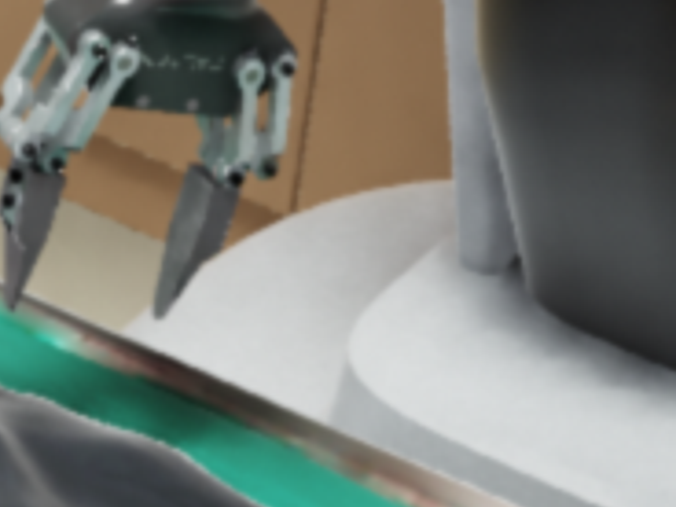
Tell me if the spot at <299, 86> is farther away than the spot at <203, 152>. yes
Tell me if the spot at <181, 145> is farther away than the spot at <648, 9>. yes
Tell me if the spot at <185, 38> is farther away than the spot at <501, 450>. no
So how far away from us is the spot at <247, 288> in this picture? 2.22 m
